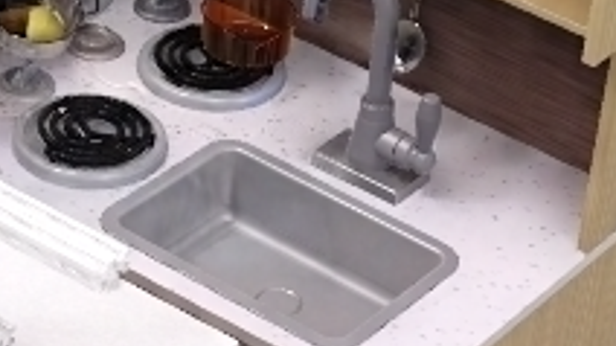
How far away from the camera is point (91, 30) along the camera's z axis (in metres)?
2.386

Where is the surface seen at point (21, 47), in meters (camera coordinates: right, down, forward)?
(-0.254, -0.111, 2.346)

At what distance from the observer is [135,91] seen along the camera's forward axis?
2.342m

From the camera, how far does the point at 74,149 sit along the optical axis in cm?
222.5

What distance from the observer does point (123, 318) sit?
198.9cm

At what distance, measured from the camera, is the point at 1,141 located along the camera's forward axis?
2260 millimetres

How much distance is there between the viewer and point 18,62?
236.5cm

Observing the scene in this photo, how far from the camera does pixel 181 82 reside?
91.93 inches

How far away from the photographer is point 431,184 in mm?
2261
